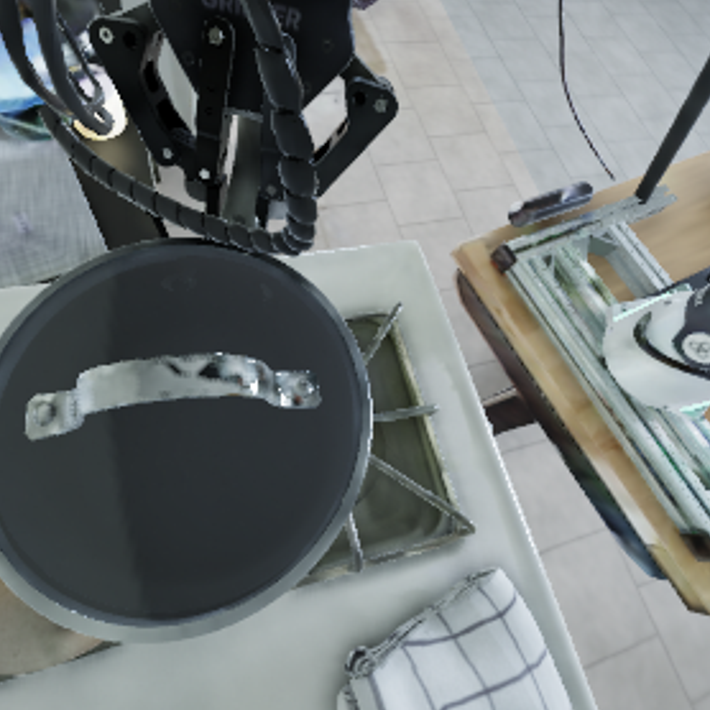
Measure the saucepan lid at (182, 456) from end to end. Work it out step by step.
Physical size ≈ 16.5 cm
Opposite edges: (28, 302), (302, 576)
Size in pixels = √((302 - 28)² + (576 - 302)²) = 387 px
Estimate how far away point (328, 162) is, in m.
0.193
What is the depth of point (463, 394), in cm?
37.9
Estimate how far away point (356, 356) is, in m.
0.194
